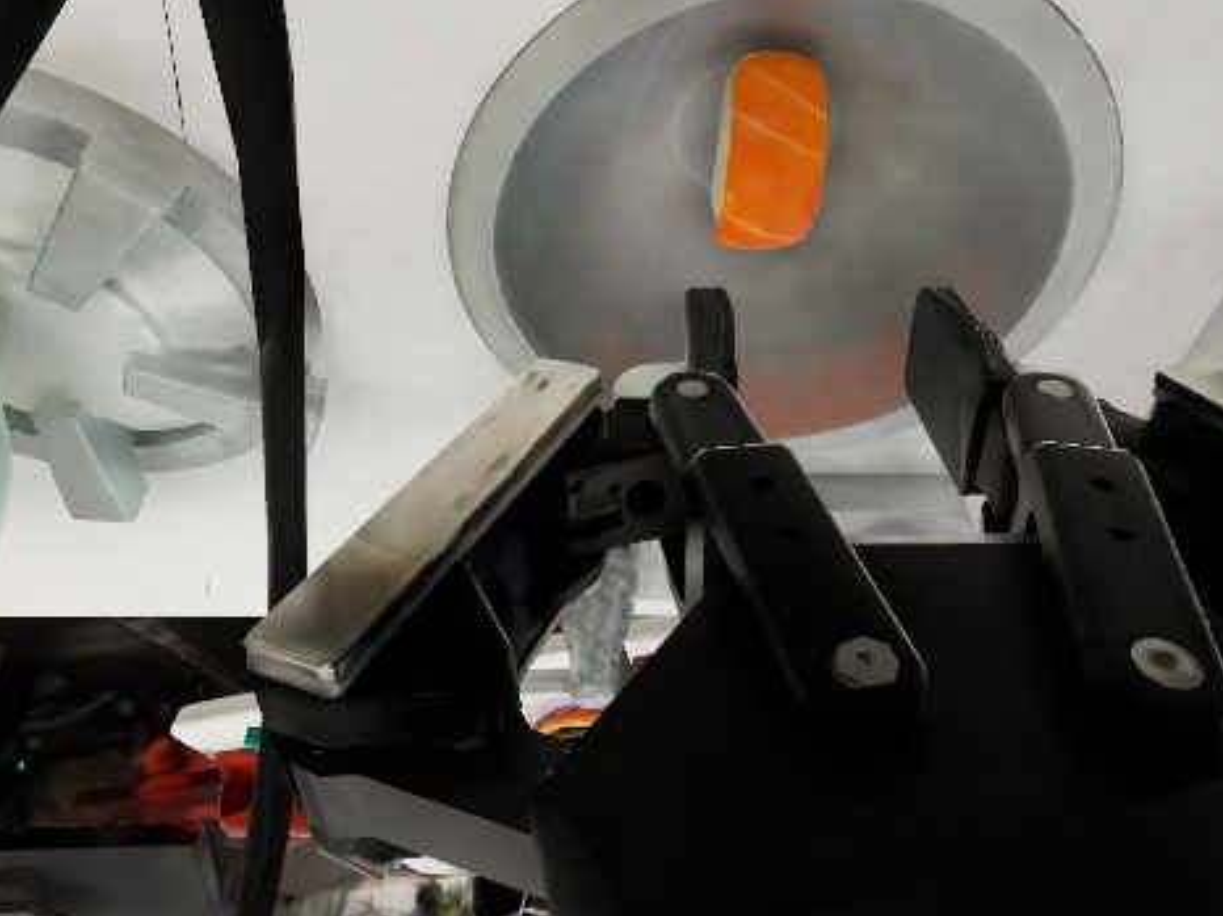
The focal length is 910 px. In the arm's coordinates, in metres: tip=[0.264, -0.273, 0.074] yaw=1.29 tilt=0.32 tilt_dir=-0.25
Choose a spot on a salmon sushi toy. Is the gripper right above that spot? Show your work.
Salmon sushi toy: at (793, 153)
Where the gripper would land: (767, 69)
Error right in the image ≈ 0.008 m
Error up in the image ≈ -0.017 m
Image right, in the arm's axes = (cos(yaw), sin(yaw)) = (cos(1.29), sin(1.29)) = (0.277, 0.961)
Image up, in the arm's axes = (-sin(yaw), cos(yaw)) = (-0.961, 0.277)
Move = error right × image right + error up × image up = 0.008 × (0.277, 0.961) + (-0.017) × (-0.961, 0.277) = (0.019, 0.003) m
Goal = tip + move = (0.264, -0.273) + (0.019, 0.003) = (0.283, -0.270) m
Distance to move = √(0.019² + 0.003²) = 0.019 m
Lined up (within 0.02 m)? 0.019 < 0.02, so yes
